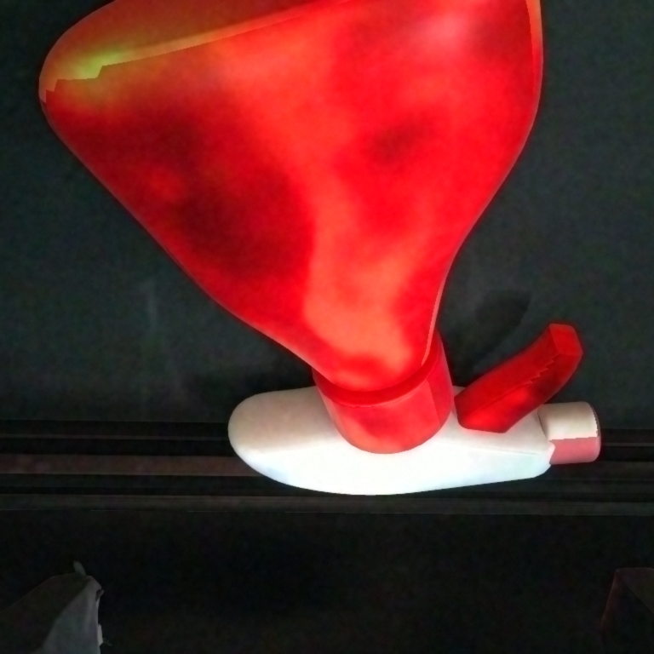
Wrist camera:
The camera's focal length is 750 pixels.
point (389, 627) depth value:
8.3 in
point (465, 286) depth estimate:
7.4 in
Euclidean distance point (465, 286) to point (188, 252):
3.1 in
